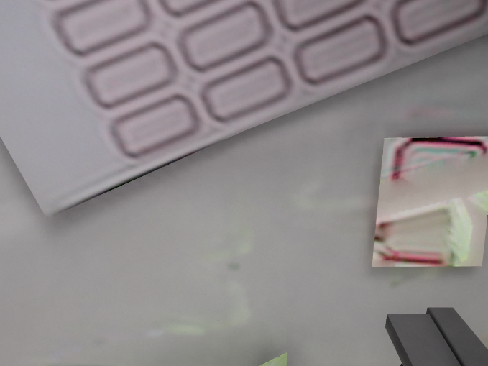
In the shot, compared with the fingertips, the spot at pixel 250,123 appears higher.
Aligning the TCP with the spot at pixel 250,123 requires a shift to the right.
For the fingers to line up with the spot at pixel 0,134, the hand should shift 2 in to the left.
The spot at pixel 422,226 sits 3 in from the gripper's fingertips.
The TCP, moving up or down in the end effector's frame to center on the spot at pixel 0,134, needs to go 1 in up.
